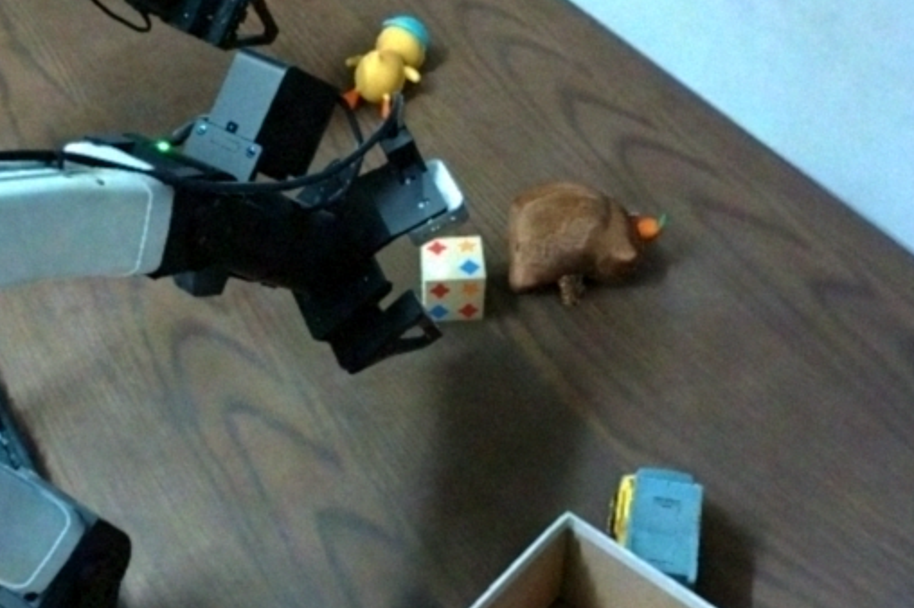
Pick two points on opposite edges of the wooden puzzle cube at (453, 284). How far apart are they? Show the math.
Physical span ≈ 6.9 cm
Opposite edges: (452, 237), (455, 319)
Apparent span = sqrt((455 - 452)^2 + (319 - 237)^2) = 82 px
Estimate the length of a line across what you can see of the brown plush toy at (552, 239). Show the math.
Physical span ≈ 11.3 cm
Opposite edges: (507, 224), (636, 267)
Apparent span = sqrt((636 - 507)^2 + (267 - 224)^2) = 136 px
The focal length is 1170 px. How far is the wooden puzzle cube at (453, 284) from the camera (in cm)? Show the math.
Depth = focal length * physical span / apparent span = 1170 * 6.9 / 82 = 98.5 cm
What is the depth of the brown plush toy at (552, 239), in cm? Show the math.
Depth = focal length * physical span / apparent span = 1170 * 11.3 / 136 = 97.2 cm
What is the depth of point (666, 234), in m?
1.030
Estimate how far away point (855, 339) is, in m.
0.938
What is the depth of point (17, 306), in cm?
103.5
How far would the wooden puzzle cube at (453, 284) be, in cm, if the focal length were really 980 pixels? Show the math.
Depth = focal length * physical span / apparent span = 980 * 6.9 / 82 = 82.5 cm
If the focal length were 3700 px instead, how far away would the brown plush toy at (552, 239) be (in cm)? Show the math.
Depth = focal length * physical span / apparent span = 3700 * 11.3 / 136 = 307.4 cm
